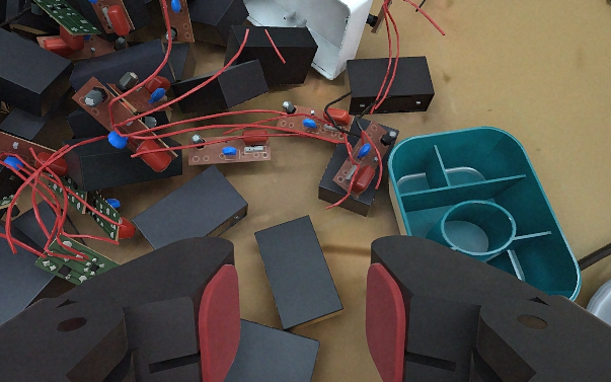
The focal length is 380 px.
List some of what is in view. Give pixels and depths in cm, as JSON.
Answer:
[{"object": "black battery", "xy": [308, 283], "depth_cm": 17.3}, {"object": "black cord", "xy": [607, 248], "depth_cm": 19.2}]

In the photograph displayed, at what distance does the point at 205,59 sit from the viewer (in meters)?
0.250

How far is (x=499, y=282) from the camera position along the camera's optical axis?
107 mm

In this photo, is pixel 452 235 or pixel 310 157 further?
pixel 310 157

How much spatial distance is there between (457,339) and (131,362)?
83mm

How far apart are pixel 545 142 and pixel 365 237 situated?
0.123 metres

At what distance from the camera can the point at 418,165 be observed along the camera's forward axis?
0.676 ft

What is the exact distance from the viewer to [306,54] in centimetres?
21.9

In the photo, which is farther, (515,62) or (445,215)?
(515,62)

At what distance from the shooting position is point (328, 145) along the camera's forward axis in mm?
223

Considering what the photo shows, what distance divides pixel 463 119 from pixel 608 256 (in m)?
0.104

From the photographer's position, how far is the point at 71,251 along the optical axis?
0.488 ft

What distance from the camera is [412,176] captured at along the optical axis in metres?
0.210

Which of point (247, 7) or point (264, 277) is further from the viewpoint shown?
point (247, 7)

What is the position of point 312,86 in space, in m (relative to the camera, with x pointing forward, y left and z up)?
(0.241, -0.004, 0.066)

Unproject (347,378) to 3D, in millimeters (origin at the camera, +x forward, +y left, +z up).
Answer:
(172, -19, -86)

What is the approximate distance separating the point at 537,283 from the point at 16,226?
0.826 feet

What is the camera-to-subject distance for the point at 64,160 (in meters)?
0.183
